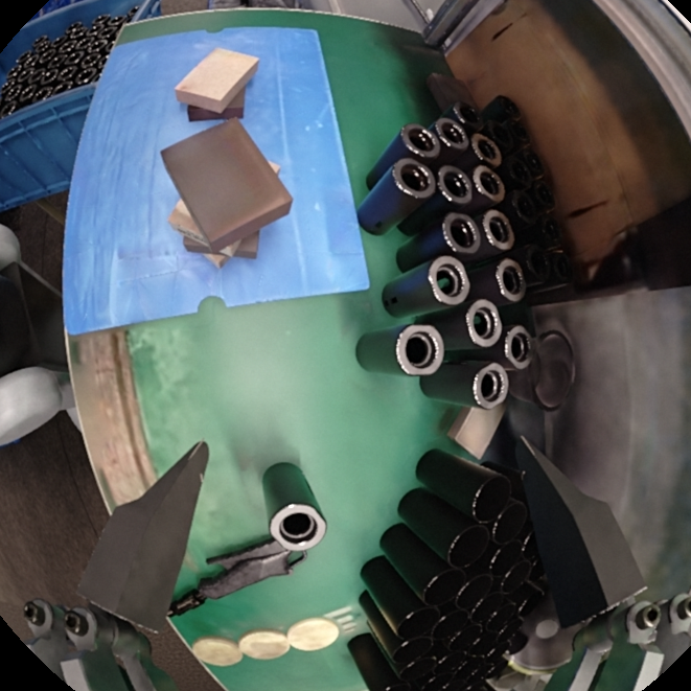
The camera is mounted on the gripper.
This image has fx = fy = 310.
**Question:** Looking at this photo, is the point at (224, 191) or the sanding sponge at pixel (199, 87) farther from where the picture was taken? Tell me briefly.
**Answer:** It's the sanding sponge at pixel (199, 87).

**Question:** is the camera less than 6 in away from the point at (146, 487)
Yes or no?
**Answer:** No.

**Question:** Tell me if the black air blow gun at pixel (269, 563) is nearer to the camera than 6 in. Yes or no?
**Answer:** No.

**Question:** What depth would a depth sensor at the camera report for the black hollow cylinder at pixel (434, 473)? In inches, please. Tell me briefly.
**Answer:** The black hollow cylinder at pixel (434, 473) sits about 13.0 in away.

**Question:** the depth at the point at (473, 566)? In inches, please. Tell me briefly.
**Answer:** I'd say 11.1 in.

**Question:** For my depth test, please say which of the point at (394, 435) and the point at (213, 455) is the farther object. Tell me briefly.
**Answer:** Probably the point at (394, 435).

